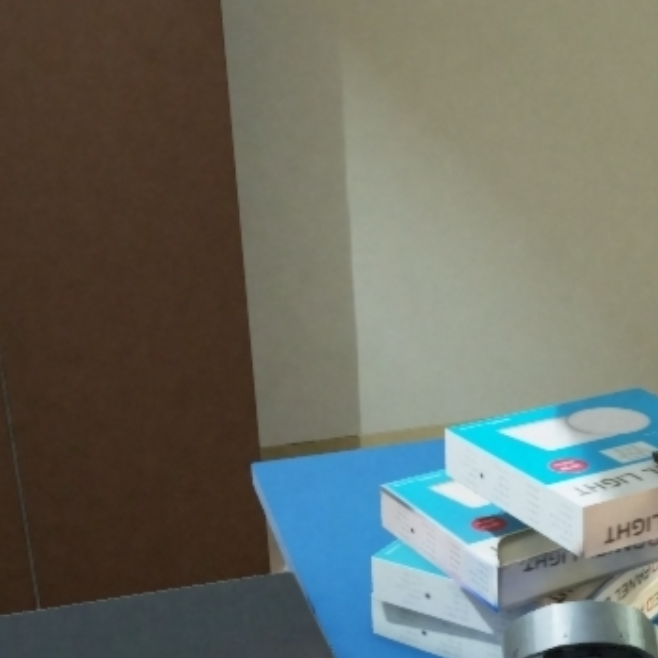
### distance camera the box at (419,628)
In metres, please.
Roughly 1.04 m.

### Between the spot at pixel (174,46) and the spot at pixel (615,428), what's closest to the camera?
The nearer one is the spot at pixel (615,428).

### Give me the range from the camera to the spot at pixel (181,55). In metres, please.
2.46 m.

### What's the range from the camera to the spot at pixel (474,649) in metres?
The camera is 1.00 m from the spot at pixel (474,649).

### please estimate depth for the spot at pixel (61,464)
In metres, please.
Around 2.61 m.

